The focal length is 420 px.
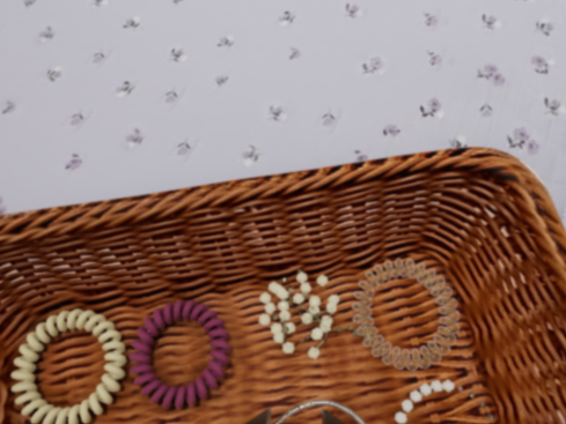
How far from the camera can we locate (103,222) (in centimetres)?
19.0

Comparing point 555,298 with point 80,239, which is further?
point 80,239

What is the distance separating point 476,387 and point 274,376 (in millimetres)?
99

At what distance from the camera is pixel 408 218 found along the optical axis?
0.712 feet

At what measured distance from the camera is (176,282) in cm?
22.4

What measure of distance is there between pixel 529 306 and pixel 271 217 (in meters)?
0.123

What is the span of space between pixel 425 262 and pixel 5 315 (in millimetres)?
221

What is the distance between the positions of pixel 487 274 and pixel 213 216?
13.7 cm

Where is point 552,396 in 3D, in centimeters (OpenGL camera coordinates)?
(11.3, -7.8, -17.2)

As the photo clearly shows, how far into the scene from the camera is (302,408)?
0.651 feet

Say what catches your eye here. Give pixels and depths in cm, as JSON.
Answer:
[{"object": "clear coil hair tie", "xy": [439, 281], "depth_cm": 21.4}, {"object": "purple coil hair tie", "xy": [196, 309], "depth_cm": 21.4}, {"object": "cream coil hair tie", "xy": [116, 387], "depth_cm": 20.2}]

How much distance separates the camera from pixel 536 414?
7.05 inches

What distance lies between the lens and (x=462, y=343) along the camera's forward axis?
210 mm

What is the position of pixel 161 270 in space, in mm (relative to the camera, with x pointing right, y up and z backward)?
(-62, -30, -218)

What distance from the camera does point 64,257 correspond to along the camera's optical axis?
0.206 metres

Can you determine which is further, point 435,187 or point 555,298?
point 435,187

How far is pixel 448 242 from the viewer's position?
22.2 centimetres

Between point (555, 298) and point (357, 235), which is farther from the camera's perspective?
point (357, 235)
